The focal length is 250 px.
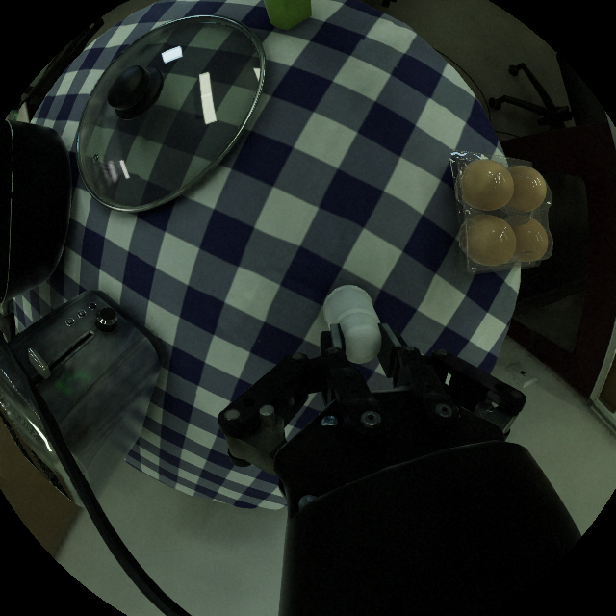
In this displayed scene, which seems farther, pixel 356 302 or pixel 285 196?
pixel 285 196

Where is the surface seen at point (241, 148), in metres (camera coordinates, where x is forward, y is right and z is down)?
(0.182, -0.060, -0.142)

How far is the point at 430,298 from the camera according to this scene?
8.89 inches

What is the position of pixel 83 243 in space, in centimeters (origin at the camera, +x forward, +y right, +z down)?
(21.1, -28.4, -8.2)

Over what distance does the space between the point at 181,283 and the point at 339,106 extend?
0.228m

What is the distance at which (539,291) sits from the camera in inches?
37.56

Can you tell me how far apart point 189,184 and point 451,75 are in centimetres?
28.8

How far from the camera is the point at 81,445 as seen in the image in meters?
0.111

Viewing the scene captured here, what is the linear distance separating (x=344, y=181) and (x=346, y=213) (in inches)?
1.13

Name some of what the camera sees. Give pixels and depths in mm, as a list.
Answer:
- white bottle (354, 318): 159 mm
- glass pot lid (157, 117): 143 mm
- clear plastic egg box (492, 199): 136 mm
- desk chair (495, 103): 602 mm

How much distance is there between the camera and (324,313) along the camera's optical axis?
0.709 ft

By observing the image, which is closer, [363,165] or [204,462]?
[363,165]

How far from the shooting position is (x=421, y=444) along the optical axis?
6.6cm

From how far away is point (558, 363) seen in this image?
48.0 centimetres

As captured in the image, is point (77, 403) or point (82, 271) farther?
point (82, 271)

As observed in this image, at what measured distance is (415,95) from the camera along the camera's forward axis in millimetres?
156

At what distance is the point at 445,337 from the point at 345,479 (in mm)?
231

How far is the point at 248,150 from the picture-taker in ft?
0.600
